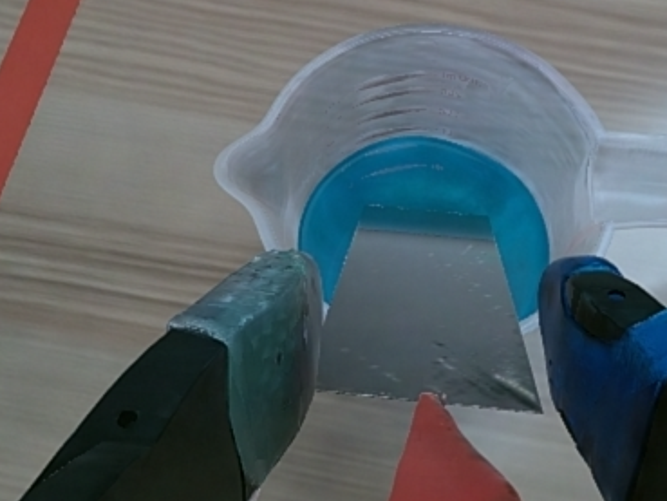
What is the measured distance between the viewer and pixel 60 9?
347 millimetres

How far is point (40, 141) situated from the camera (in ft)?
1.078

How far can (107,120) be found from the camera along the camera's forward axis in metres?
0.329

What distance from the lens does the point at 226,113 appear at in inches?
12.85

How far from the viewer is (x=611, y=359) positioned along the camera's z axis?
0.100m

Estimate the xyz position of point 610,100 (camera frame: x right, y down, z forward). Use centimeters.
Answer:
(10.6, -5.7, 31.5)

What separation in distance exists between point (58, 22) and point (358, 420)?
0.642 feet

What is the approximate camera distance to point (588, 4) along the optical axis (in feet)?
1.079

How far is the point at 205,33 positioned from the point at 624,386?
0.897 feet

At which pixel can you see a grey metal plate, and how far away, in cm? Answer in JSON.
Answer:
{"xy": [429, 308], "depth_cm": 20.3}

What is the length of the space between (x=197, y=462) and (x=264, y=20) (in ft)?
0.869

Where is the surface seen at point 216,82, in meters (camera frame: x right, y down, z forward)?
(-0.045, -0.065, 0.331)

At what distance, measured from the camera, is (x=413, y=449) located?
0.460 ft

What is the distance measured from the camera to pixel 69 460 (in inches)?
3.46
